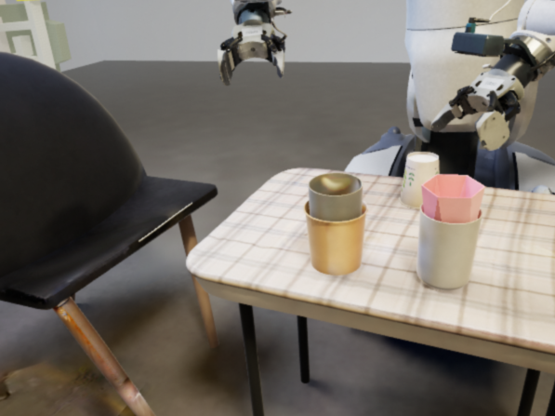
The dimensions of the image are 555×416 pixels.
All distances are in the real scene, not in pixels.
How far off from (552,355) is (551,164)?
3.111 feet

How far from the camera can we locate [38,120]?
92.5 centimetres

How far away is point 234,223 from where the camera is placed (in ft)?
2.710

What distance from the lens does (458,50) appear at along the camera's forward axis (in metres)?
0.691

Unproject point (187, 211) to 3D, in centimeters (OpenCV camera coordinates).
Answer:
(-19.9, 0.8, 106.3)

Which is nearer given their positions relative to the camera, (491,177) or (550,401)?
(550,401)

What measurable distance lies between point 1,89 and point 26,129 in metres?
0.084

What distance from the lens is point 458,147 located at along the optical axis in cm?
132.3

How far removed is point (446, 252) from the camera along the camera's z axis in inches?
23.12

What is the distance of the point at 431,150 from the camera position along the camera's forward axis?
1347 mm

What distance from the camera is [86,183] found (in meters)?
0.990

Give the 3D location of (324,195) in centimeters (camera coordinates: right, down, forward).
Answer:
(6.1, -1.5, 61.5)

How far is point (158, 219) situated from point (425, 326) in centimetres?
62.5

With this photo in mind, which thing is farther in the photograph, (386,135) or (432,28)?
(386,135)

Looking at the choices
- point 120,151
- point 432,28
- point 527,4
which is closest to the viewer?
point 527,4

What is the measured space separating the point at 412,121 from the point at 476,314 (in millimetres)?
585

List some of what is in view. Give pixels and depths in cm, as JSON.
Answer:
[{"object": "pink faceted cup", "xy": [455, 192], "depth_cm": 61.7}, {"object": "tan cup", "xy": [336, 248], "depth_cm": 64.4}]

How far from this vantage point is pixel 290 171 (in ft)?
3.350
